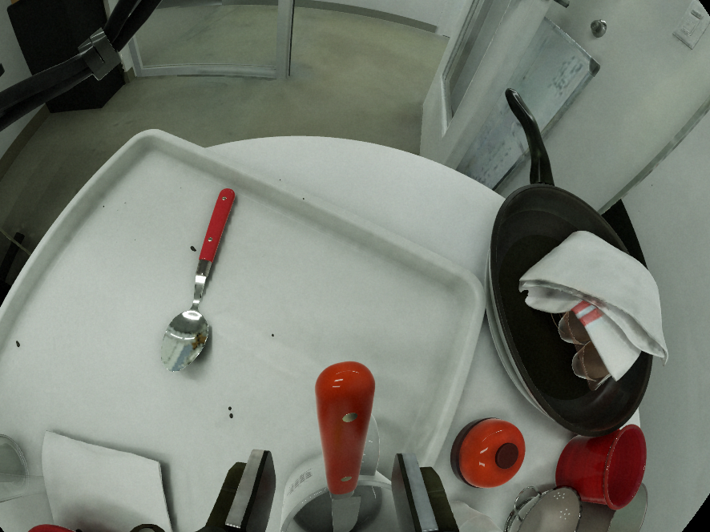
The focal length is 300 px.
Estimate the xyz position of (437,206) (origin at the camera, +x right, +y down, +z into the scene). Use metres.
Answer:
(0.100, -0.071, 0.349)

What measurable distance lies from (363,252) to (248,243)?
0.113 meters

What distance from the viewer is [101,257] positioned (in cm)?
23.7

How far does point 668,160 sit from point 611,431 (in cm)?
53.9

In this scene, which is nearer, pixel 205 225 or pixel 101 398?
pixel 101 398

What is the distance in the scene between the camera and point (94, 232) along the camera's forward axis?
0.805 feet

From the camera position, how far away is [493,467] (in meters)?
0.193

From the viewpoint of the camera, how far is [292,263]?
0.278 metres

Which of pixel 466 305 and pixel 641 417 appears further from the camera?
pixel 641 417

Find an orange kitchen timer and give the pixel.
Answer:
[502,443]

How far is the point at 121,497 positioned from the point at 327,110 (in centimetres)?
170.4

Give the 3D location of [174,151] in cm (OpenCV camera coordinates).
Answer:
(-21.4, -13.4, 29.5)

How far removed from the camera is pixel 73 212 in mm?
228

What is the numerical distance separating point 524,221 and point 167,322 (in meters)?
0.427

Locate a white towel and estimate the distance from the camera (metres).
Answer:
(631,312), 0.207 metres

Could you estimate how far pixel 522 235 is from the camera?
352mm

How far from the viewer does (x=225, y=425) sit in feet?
0.671

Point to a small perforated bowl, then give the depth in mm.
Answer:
(541, 516), 199 mm

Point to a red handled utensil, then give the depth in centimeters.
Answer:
[346, 446], 9.0 centimeters

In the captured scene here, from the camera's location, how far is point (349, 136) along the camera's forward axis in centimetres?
142.3

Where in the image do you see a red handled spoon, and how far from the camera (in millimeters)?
(191, 341), 222 millimeters

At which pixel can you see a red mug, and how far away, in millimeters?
[596, 461], 182 millimeters

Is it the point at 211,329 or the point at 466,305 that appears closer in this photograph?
the point at 211,329
